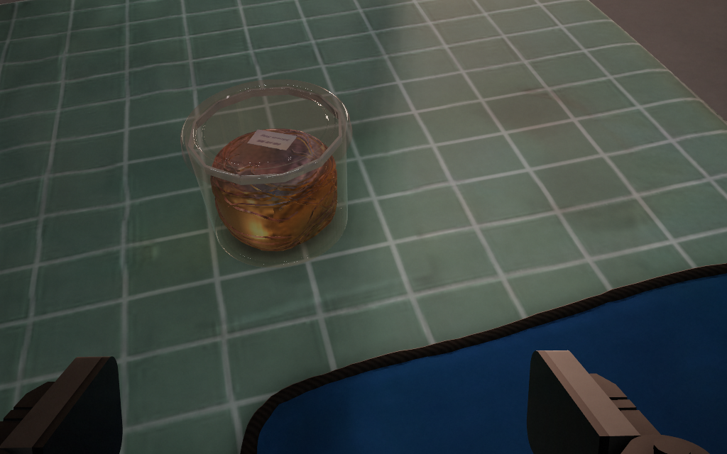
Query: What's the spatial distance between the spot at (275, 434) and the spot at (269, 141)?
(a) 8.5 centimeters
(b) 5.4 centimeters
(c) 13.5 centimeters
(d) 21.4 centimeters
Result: c
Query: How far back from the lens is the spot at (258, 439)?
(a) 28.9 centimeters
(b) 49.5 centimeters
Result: a
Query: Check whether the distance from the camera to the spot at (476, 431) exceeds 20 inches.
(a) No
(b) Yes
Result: a
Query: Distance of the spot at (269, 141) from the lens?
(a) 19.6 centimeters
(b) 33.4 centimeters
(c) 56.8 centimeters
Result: b
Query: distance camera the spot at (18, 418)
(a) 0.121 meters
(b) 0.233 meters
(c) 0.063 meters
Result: a
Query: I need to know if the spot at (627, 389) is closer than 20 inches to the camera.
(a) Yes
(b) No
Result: a
